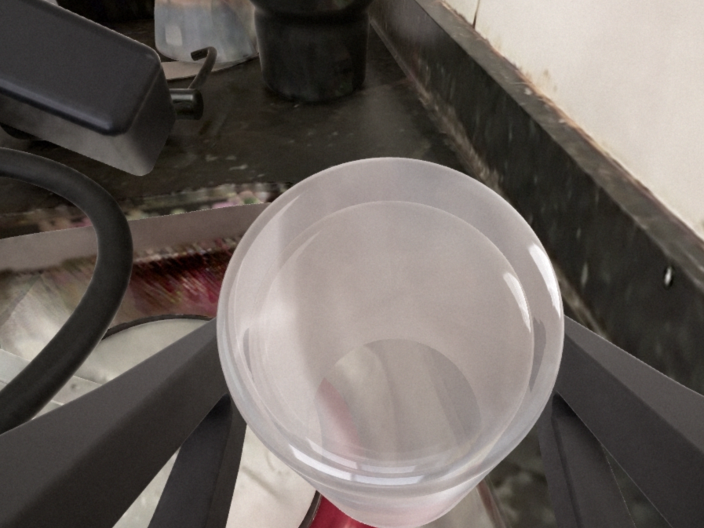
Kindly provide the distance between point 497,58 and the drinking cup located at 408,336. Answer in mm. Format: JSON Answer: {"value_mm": 374}
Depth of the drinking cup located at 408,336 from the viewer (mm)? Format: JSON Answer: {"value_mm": 69}
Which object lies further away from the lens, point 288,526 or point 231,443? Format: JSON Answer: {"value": "point 288,526"}
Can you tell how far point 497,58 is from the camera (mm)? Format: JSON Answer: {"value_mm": 386}
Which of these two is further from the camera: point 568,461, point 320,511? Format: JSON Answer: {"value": "point 320,511"}
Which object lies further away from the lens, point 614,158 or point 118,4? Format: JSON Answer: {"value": "point 118,4"}
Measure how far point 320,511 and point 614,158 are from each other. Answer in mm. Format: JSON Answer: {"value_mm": 310}
